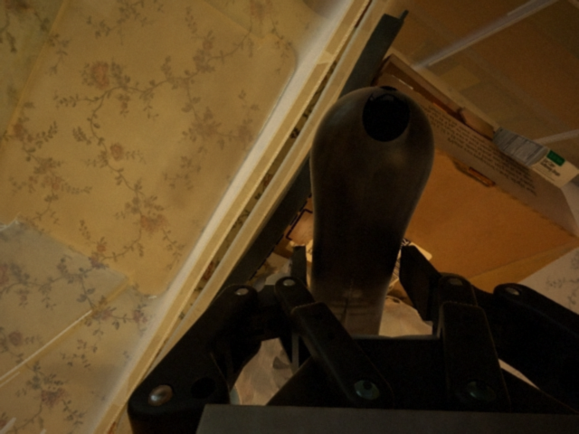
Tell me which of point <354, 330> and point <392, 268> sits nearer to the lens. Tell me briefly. Out of point <354, 330> and point <392, 268>, closest to the camera is point <392, 268>.
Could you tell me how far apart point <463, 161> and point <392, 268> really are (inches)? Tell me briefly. The distance from point <463, 161> to point <392, 268> is 9 inches.
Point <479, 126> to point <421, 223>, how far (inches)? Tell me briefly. A straight line from point <479, 126> to point <421, 223> would be 6 inches long.
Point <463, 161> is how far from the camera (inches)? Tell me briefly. The distance from the camera to point <463, 161> is 12 inches.
